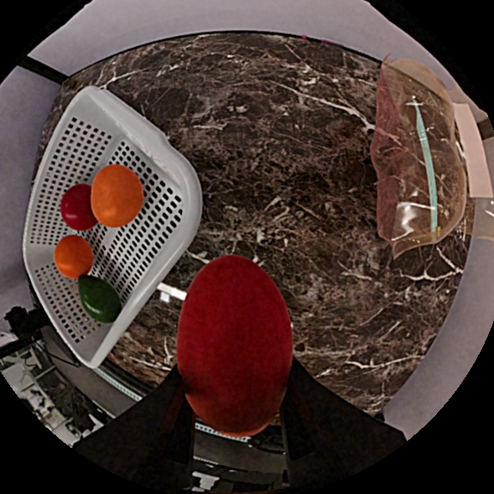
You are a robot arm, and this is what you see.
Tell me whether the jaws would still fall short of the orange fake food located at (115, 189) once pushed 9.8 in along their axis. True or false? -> False
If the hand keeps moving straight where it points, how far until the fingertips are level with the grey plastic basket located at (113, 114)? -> 3.8 in more.
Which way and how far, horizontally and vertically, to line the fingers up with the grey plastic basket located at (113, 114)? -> 4.4 in to the left and 6.0 in up should do it.
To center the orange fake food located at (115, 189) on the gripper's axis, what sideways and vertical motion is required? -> In gripper coordinates, pointing the fingers straight at the orange fake food located at (115, 189) calls for a shift of 5.2 in to the left and 3.0 in up.
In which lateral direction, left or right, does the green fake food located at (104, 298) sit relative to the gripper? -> From what I can see, left.
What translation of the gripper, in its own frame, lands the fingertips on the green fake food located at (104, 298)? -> In the end effector's frame, the offset from the fingertips to the green fake food located at (104, 298) is 7.3 in to the left, 2.8 in down and 4.8 in forward.
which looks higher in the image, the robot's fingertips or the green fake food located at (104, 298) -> The green fake food located at (104, 298) is higher in the image.
